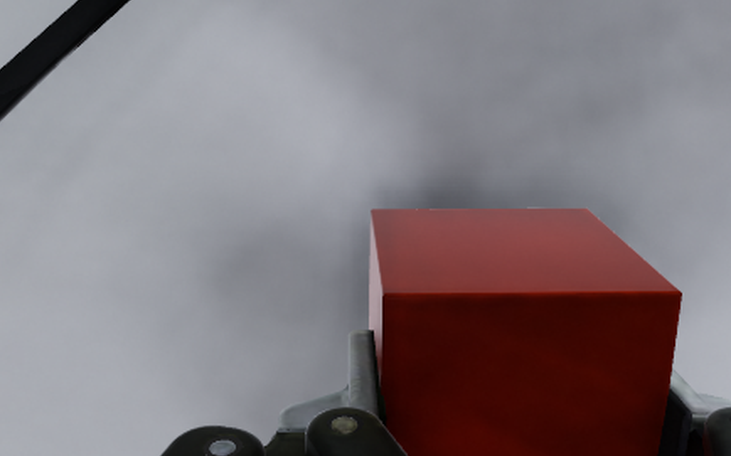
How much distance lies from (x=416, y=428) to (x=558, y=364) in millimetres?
27

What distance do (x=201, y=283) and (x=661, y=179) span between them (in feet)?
0.406

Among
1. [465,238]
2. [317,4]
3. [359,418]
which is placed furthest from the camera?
[317,4]

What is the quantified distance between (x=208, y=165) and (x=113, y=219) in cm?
2.9

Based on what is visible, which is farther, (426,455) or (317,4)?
(317,4)

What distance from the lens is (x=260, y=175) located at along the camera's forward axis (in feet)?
0.646

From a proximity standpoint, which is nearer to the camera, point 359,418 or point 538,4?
point 359,418

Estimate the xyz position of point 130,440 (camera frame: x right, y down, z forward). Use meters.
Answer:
(-0.066, 0.060, 0.216)

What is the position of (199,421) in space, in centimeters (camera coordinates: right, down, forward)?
(-4.7, 5.4, 21.5)

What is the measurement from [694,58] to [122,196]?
0.149 metres

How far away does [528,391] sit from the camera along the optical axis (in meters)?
0.135

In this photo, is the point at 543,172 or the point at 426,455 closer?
the point at 426,455

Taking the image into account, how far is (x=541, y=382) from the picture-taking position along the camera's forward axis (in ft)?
0.440

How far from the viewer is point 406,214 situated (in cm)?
17.3

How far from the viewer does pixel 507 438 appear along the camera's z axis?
0.137 meters

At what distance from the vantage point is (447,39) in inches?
7.45

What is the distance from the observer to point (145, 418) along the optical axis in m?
0.214

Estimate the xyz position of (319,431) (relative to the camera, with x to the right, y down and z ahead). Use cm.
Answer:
(-0.7, 3.1, 11.7)

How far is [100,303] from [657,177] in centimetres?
15.1

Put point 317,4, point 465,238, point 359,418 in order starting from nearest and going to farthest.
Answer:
point 359,418 → point 465,238 → point 317,4

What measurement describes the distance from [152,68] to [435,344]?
0.105 meters

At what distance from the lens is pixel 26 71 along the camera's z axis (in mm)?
101

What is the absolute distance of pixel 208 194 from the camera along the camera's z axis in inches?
7.78
